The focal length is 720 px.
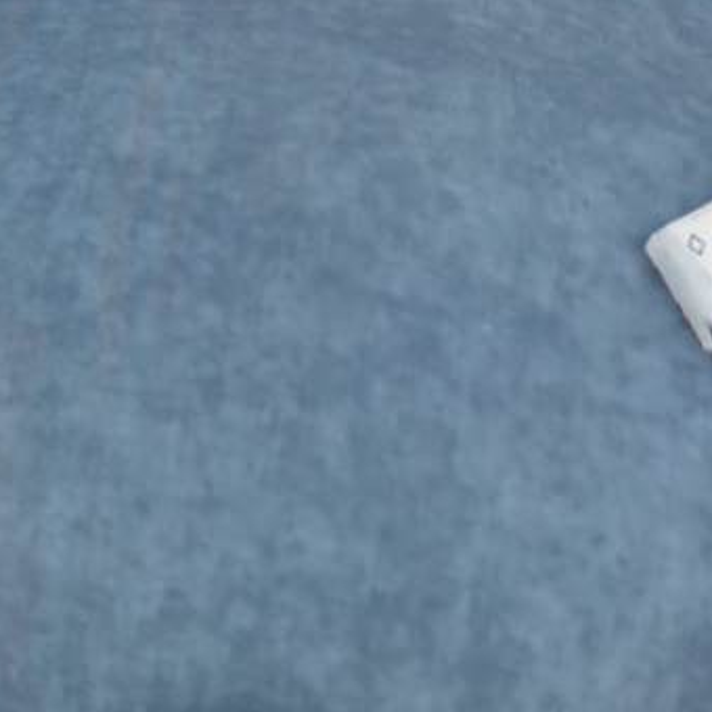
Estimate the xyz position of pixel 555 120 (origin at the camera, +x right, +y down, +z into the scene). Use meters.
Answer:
(0.092, -0.110, 0.315)

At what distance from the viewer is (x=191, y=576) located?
0.24m

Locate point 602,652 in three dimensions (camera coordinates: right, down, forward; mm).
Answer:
(101, 112, 259)

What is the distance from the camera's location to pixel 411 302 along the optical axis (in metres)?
0.28

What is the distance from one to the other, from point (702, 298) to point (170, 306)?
0.22 m

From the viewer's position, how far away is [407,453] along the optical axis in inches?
10.41

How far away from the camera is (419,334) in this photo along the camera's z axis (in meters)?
0.28

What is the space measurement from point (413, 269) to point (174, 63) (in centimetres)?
13.5

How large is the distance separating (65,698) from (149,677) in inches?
1.29

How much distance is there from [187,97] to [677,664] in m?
0.31

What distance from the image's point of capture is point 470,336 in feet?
0.92

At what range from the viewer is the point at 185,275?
268mm

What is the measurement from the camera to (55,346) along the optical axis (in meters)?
0.25

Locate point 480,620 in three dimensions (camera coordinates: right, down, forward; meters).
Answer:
(0.048, 0.096, 0.254)

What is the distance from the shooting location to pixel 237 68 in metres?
0.29

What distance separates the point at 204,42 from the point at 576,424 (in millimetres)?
223

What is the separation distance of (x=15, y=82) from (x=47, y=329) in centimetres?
12.0

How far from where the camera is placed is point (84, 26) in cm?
29.1
